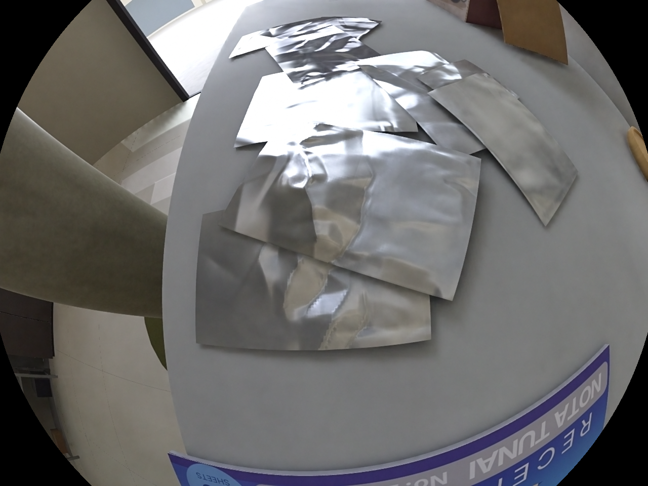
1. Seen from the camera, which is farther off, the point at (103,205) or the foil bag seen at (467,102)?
the point at (103,205)
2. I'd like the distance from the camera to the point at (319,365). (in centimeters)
9.0 cm
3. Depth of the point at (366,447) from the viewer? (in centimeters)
7.4 cm
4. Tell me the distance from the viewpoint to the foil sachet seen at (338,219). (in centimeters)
10.3 cm
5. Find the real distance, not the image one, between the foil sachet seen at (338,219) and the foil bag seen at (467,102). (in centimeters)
12.0 cm
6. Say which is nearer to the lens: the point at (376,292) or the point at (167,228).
the point at (376,292)
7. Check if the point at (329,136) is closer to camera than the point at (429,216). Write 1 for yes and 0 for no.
0
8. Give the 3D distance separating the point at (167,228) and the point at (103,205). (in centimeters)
11.0 cm
